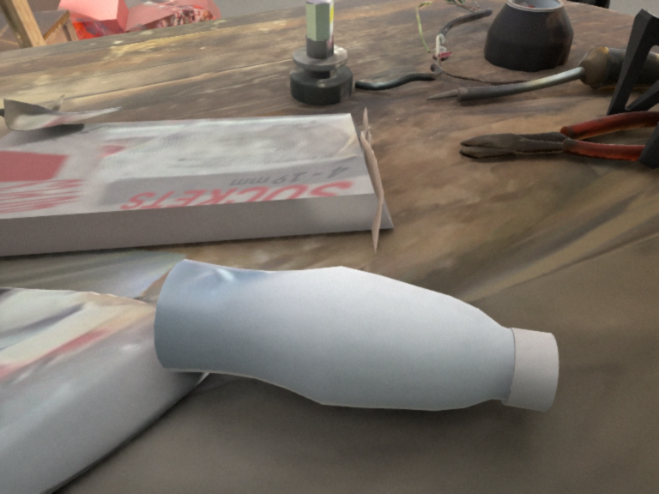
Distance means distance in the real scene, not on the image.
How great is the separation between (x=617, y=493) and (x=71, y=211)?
302 mm

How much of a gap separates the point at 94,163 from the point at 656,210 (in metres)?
0.369

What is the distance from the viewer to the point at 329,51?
0.414 meters

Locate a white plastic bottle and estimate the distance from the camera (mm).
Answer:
(326, 361), 179 mm

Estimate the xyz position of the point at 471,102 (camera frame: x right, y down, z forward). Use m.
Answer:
(0.123, -0.125, 0.424)

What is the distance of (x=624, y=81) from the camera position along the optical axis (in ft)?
1.176

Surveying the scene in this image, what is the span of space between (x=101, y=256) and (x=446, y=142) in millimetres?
255

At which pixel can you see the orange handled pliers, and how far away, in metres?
[488, 147], 0.357 metres

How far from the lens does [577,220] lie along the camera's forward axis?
0.301 m

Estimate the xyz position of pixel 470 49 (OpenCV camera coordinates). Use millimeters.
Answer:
(148, -208, 515)

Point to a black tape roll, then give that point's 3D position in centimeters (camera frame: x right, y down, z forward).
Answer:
[548, 24], at (20.1, -20.4, 44.8)

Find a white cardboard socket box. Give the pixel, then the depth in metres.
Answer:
(240,193), 0.298 metres

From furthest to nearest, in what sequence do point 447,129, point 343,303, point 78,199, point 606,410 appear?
point 447,129 > point 78,199 > point 606,410 > point 343,303

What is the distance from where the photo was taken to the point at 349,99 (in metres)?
0.435

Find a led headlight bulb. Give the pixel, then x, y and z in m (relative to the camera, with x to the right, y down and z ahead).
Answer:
[314, 69], at (-0.013, -0.149, 0.410)

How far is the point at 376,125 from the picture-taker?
15.71 inches

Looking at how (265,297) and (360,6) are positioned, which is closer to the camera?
(265,297)

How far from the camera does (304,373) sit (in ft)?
0.602

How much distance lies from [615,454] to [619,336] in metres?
0.063

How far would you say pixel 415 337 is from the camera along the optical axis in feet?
0.584

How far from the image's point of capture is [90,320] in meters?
0.237

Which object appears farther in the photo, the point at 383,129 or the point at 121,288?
the point at 383,129
